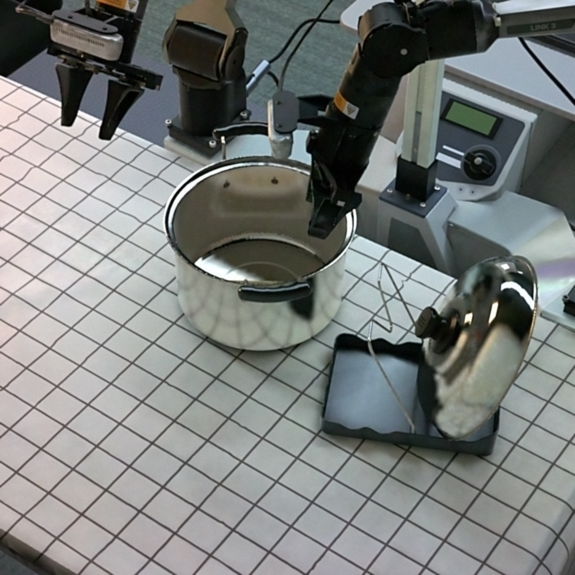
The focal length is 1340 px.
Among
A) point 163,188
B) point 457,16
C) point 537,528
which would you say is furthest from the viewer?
point 163,188

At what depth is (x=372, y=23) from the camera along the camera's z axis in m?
1.32

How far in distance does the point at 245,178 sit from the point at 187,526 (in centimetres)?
45.9

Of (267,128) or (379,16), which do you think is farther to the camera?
(267,128)

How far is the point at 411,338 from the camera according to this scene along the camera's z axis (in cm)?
161.6

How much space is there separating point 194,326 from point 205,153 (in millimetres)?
315

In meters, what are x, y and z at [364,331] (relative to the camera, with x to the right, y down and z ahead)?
(0.092, 0.053, 1.621)

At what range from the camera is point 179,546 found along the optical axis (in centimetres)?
140.3

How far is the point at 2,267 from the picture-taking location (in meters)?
1.69

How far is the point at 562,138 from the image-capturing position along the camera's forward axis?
2001 mm

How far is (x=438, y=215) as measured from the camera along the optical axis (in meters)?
1.78

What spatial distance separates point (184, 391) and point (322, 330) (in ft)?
0.62

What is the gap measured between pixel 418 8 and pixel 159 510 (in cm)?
58.7

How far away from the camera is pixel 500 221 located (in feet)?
6.02

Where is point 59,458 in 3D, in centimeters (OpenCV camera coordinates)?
(-25.1, 18.9, 148.1)

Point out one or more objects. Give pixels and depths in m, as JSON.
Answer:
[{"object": "black rack", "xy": [382, 407], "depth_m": 1.536}, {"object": "silver pot lid", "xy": [461, 329], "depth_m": 1.424}]

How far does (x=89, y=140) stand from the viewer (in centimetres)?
186.8

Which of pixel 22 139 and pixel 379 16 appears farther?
pixel 22 139
